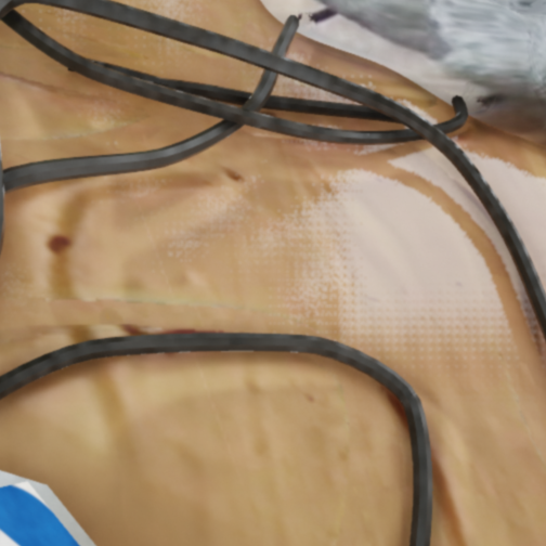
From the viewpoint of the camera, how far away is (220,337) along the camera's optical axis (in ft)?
0.859

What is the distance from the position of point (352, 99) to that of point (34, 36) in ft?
0.457

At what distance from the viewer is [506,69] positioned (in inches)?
15.34

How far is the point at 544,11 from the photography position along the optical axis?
41.6cm

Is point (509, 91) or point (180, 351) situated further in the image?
point (509, 91)

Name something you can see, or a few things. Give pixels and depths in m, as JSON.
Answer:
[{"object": "grey rag", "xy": [479, 13], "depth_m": 0.402}]

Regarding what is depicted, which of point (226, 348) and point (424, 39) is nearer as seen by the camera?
point (226, 348)

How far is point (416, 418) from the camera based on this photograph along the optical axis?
0.266 m

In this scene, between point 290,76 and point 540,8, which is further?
point 540,8

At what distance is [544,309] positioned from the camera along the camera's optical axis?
1.028 ft

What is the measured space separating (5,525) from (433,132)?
25.7cm

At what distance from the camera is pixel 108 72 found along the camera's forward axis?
0.300m

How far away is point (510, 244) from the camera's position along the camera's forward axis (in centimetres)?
33.4

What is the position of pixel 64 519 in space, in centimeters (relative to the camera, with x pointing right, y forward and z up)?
(-5.0, 18.1, -6.0)

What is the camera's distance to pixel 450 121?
1.248 ft

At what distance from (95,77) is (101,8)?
0.030 m

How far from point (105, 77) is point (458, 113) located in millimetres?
184

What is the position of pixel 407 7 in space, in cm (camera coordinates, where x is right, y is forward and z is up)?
(7.0, 40.4, 13.9)
